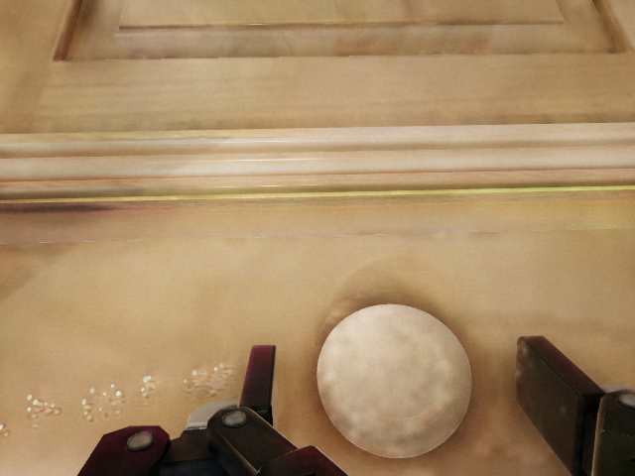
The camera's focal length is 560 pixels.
Is the gap between the camera and the surface at column 15, row 405 smaller than 30 cm? yes
Calculate the distance from the surface at column 276, row 73 to the surface at column 90, row 261. In cm, please. Round it. Number only. 12
What's the depth to the surface at column 607, row 359? In cm, please. Round it. Number only. 18
How far back from the lens is the surface at column 80, row 253? In cm, please. Round it. Number only. 20
When you look at this photo, can you tell me which of the two, the surface at column 276, row 73 or the surface at column 565, row 263, is positioned farther away from the camera that took it? surface at column 276, row 73
The surface at column 90, row 261 is how far from the camera? In cm, please. Round it. Number only. 20
The surface at column 610, row 180 — depth? In cm, please. Round it. Number only. 23
If you stretched a string from the surface at column 15, row 405 straight to the surface at column 607, row 359, how long would it be? In cm, please. Round it. Number only. 19
